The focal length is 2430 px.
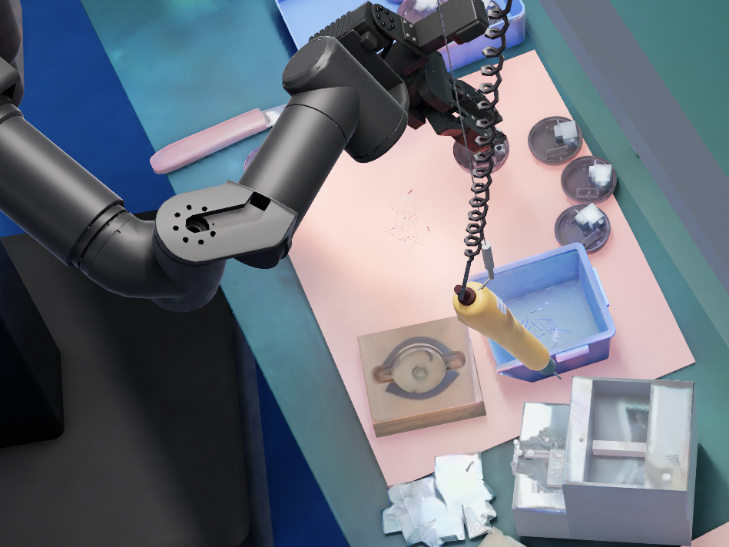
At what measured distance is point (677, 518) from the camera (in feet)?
8.25

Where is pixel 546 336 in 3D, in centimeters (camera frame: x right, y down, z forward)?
(20.4, 7.1, 272.2)

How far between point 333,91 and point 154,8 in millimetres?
640

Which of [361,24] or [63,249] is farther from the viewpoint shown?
[361,24]

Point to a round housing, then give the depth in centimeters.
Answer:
(588, 177), 281.7 centimeters

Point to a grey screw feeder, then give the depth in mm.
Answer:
(627, 440), 2545 mm

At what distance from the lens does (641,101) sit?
4.813ft

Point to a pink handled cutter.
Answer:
[211,143]

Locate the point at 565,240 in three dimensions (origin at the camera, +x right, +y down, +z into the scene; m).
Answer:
(0.230, -0.037, 2.778)

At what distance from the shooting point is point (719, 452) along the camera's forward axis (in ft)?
8.62

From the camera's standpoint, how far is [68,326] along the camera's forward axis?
3.46m

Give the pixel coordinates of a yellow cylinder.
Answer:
(492, 313)

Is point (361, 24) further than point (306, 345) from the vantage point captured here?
No

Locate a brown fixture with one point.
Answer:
(435, 389)

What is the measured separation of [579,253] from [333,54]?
0.41 meters

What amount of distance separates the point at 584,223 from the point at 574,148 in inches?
4.53

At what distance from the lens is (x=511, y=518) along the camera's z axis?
8.606ft

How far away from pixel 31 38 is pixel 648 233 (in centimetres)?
160.0

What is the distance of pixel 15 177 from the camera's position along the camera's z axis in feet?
7.74

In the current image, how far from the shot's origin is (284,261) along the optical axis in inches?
111.35

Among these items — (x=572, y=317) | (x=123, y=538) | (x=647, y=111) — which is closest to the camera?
(x=647, y=111)

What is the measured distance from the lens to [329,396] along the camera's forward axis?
107.49 inches
